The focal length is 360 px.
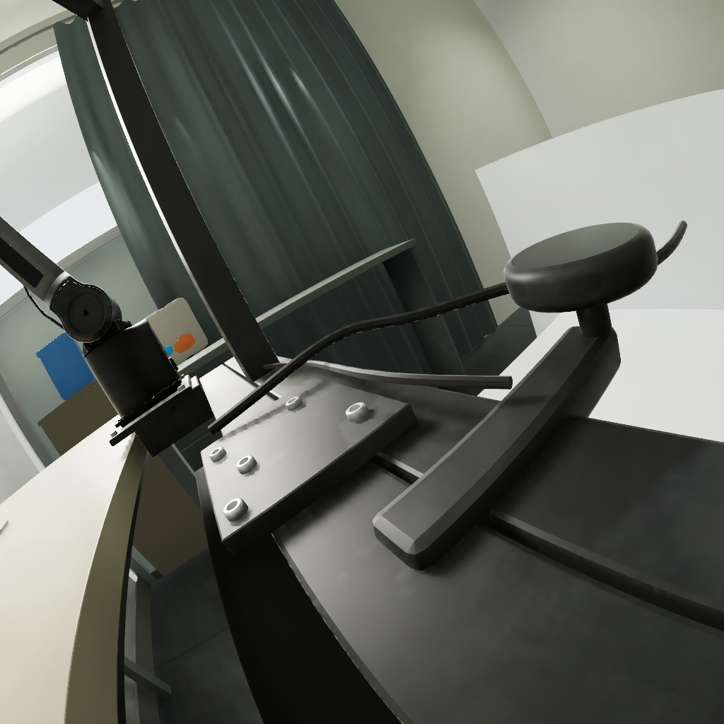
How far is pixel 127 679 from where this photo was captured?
2.046ft

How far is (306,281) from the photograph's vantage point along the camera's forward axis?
147.0 cm

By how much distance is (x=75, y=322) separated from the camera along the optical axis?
0.293 m

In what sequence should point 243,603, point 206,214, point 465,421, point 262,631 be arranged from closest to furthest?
1. point 465,421
2. point 262,631
3. point 243,603
4. point 206,214

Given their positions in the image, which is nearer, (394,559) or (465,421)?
(394,559)

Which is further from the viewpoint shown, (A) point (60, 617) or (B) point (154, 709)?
(B) point (154, 709)

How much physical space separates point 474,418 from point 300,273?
1.429 meters

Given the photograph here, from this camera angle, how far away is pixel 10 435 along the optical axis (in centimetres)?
87.2

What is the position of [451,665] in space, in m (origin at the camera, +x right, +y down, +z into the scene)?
(0.015, 0.052, 0.045)

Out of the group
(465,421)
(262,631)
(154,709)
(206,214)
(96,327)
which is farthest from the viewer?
(206,214)

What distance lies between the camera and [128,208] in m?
1.093

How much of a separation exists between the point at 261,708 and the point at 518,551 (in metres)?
0.190

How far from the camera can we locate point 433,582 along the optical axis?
0.211 ft

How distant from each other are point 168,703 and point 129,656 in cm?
21.5

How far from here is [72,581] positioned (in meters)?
0.121

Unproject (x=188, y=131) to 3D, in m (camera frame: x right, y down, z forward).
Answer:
(-0.712, -0.947, 1.149)

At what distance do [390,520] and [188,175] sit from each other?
60.71 inches

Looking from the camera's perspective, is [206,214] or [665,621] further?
[206,214]

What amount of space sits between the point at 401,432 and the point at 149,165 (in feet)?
0.968

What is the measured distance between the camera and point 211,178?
122.0 cm

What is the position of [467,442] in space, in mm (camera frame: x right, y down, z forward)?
(28, 22, 93)

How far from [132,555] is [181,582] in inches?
10.49

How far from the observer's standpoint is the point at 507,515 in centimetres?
7.1
